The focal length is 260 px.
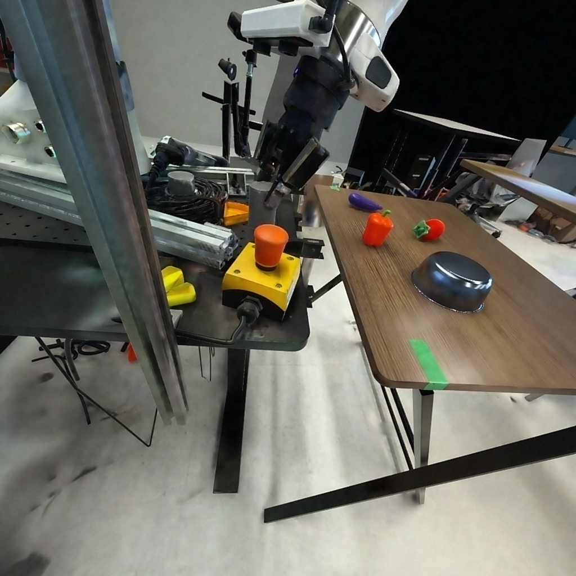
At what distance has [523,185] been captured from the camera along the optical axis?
0.563m

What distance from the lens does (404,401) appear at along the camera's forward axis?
41.15 inches

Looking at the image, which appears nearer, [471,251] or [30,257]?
[30,257]

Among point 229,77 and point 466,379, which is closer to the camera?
point 466,379

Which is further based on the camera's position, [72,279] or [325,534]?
[325,534]

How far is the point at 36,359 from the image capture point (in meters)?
0.930

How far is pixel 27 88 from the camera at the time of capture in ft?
1.064

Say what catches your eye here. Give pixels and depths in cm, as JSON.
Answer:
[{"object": "silver bowl", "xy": [468, 291], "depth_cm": 37.7}, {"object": "orange pepper", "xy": [379, 226], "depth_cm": 47.9}, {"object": "yellow box", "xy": [263, 295], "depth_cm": 29.2}, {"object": "purple eggplant", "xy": [361, 203], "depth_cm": 63.9}]

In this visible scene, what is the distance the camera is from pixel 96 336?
0.903 ft

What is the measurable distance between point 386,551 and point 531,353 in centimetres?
71.9

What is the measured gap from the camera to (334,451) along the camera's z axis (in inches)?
33.94

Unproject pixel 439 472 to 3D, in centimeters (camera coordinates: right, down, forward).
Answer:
(28.1, 34.2, 47.4)

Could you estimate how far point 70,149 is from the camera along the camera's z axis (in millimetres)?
133

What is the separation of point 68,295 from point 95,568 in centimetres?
73.1

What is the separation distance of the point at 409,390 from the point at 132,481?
1.028 metres

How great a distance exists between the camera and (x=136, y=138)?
40.4 cm

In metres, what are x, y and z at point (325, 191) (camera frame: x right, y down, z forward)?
(0.107, -0.271, 0.720)

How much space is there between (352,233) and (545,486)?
1.154m
